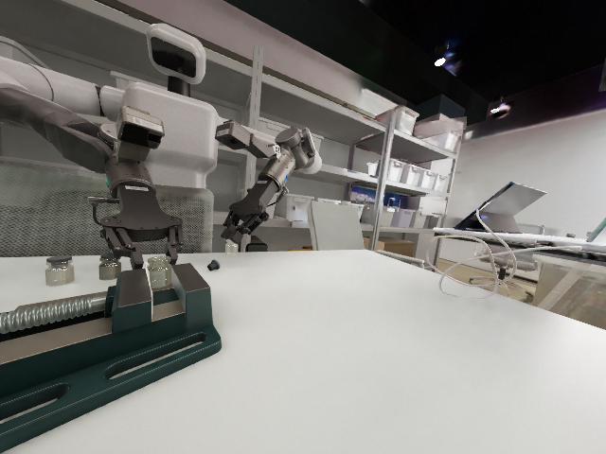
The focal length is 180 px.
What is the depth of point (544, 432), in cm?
11.4
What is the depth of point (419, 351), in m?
0.173
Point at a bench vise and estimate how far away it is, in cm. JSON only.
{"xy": [78, 347], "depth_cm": 11.5}
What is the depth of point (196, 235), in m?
0.423
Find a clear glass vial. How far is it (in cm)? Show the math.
Position in the image: (60, 275)
Opposite edges: (58, 263), (61, 285)
Size in the image = √((61 − 58)² + (285 − 263)²) = 22 px
Physical size ≈ 2.8 cm
Depth = focal length × physical size ÷ size in the image = 180 × 2.8 ÷ 22 = 22.9 cm
